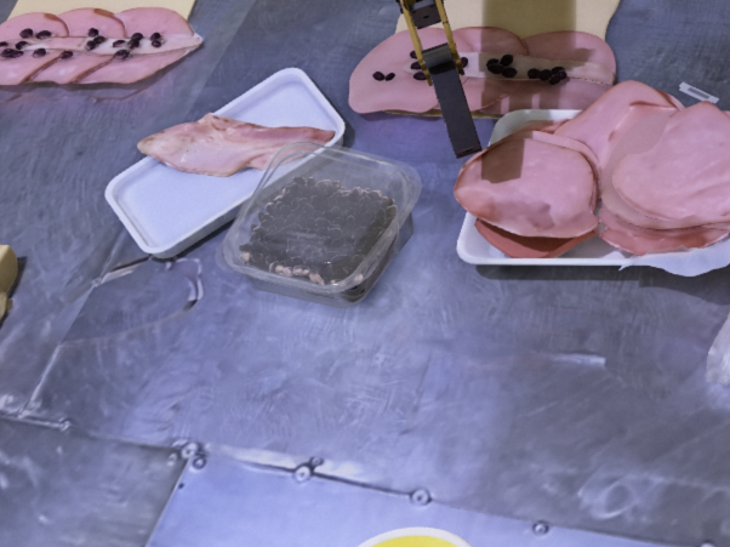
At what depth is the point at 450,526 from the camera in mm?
1173

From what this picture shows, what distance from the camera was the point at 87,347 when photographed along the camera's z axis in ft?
4.580

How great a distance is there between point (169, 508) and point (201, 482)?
0.033 m

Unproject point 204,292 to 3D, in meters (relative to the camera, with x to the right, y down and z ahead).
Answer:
(-0.139, 0.017, 1.395)

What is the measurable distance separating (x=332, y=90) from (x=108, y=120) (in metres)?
0.234

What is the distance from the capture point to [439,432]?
122.8 centimetres

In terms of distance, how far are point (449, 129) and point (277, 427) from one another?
274 millimetres

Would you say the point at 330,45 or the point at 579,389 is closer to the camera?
the point at 579,389

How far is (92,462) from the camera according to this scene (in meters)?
1.313

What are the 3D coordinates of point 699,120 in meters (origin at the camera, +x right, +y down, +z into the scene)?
(0.270, -0.124, 1.299)

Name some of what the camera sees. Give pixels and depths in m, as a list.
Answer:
- ham slice (707, 159): 1.276 m
- bacon strip (189, 40): 1.608 m
- white foam tray (183, 216): 1.457 m
- clear plastic container (277, 237): 1.319 m

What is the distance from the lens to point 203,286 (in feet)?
4.594

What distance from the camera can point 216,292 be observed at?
54.76 inches

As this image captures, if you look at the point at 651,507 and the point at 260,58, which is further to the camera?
the point at 260,58

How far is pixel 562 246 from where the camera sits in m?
1.280

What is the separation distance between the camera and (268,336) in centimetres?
134.1

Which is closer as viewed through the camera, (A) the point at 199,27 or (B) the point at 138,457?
(B) the point at 138,457

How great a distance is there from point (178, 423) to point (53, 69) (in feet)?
1.604
